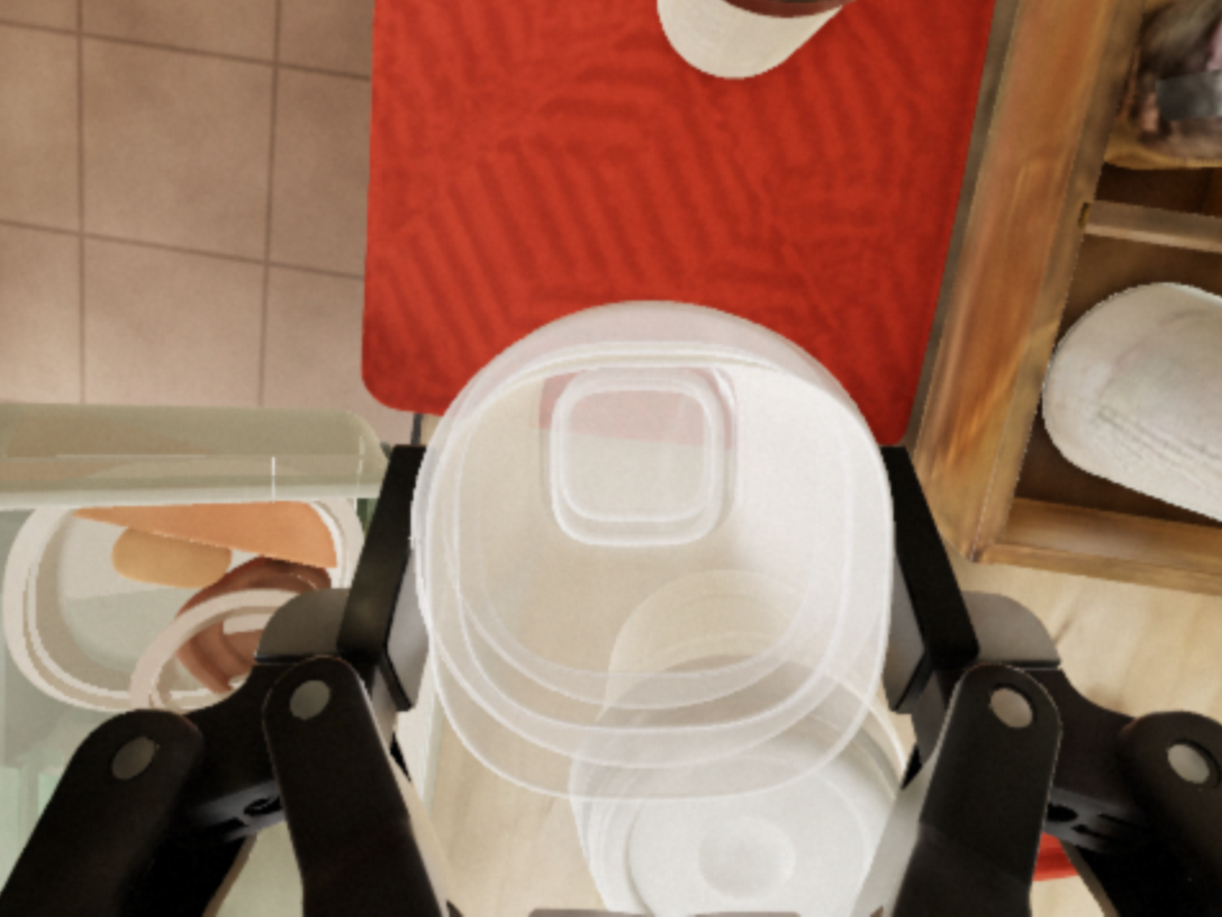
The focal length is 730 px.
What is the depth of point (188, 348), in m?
1.192
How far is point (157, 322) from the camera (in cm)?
118.5
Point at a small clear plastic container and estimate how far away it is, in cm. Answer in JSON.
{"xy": [571, 635], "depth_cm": 13.6}
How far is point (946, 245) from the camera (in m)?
0.232
